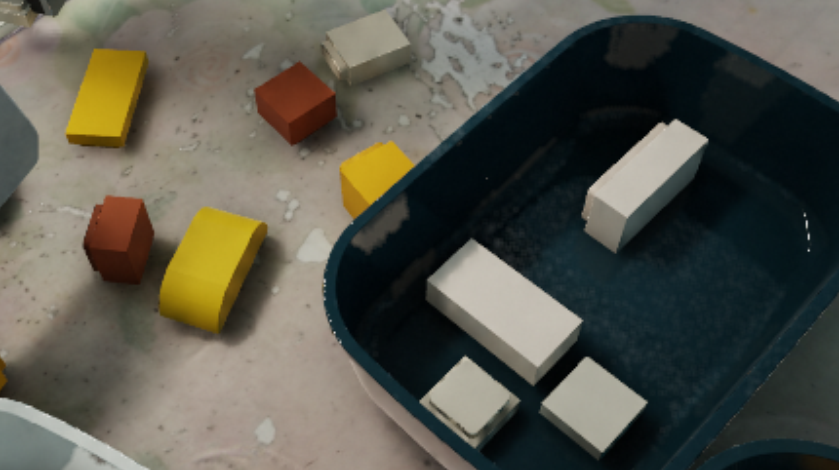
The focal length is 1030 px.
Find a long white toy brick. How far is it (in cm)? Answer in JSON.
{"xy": [533, 334], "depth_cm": 45.3}
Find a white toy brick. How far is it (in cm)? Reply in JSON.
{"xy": [367, 57], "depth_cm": 57.4}
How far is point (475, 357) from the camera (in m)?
0.47
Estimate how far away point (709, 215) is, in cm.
50.8
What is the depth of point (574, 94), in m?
0.53
